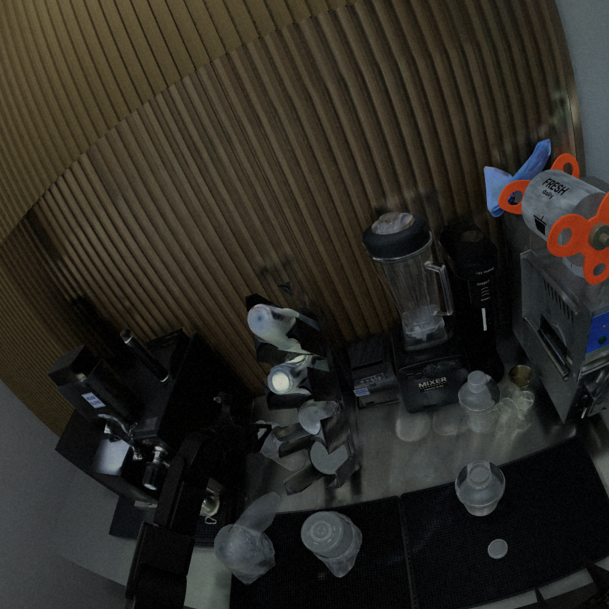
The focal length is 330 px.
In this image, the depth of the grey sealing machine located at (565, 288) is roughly 40.3 cm.
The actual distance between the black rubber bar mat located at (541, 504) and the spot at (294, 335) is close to 65.2 cm.
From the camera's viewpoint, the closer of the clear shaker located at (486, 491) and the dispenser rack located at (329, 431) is the clear shaker.
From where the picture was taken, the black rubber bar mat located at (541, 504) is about 47.6 cm away.
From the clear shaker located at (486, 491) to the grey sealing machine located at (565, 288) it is 36.6 cm.
